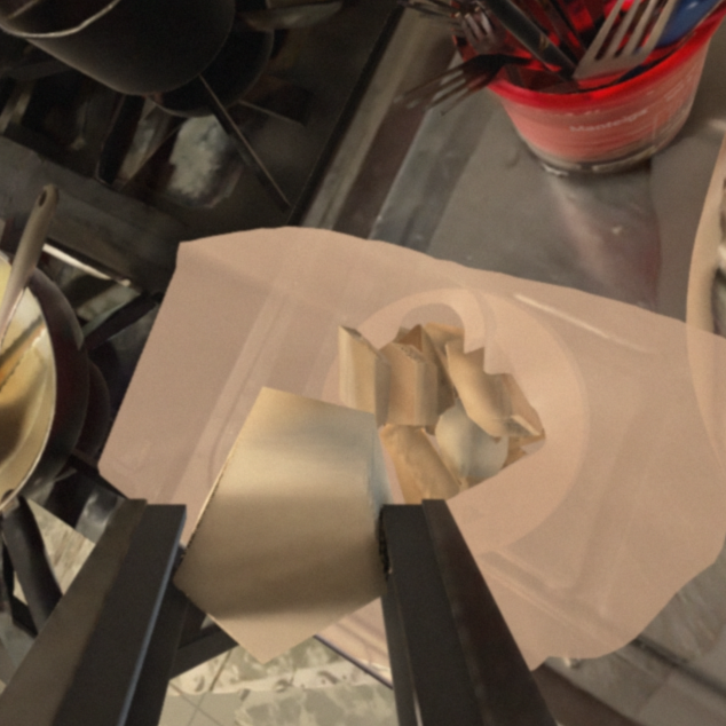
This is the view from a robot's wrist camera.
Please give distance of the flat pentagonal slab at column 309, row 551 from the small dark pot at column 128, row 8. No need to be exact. 48 cm
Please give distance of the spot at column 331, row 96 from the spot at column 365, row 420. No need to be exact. 63 cm
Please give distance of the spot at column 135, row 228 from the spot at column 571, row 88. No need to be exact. 40 cm
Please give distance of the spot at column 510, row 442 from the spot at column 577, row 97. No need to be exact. 16 cm
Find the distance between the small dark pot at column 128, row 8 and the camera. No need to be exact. 54 cm
